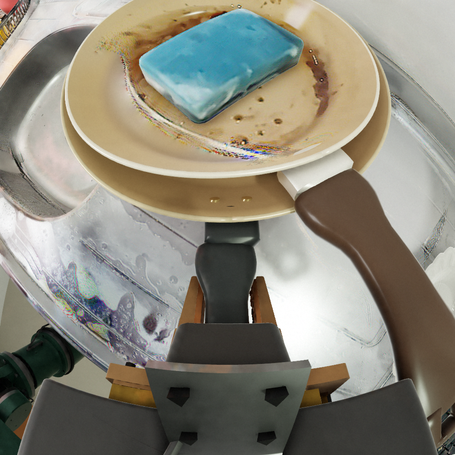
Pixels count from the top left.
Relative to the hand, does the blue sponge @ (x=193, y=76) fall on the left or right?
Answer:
left
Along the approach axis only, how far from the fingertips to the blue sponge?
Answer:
2.5 inches
